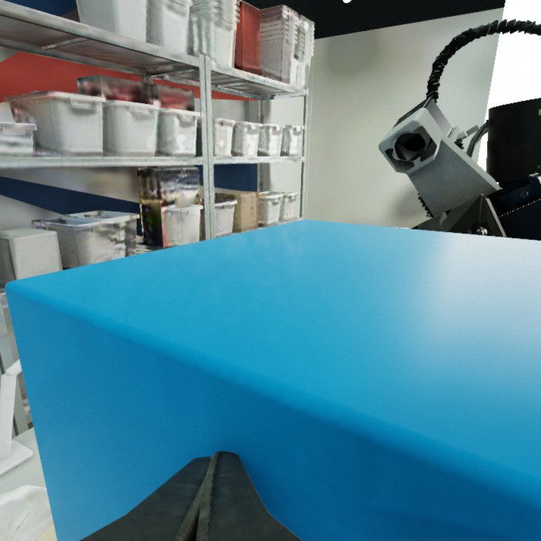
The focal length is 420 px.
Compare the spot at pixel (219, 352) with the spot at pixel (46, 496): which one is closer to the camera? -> spot at pixel (219, 352)
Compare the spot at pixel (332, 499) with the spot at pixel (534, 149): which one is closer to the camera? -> spot at pixel (332, 499)
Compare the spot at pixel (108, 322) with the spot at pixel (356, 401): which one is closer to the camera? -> spot at pixel (356, 401)
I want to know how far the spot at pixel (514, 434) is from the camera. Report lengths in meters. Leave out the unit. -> 0.063
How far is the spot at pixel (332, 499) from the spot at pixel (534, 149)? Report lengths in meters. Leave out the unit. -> 0.355
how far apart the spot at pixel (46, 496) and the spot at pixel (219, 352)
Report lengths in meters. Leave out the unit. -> 0.590
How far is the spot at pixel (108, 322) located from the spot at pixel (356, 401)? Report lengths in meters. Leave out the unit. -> 0.066
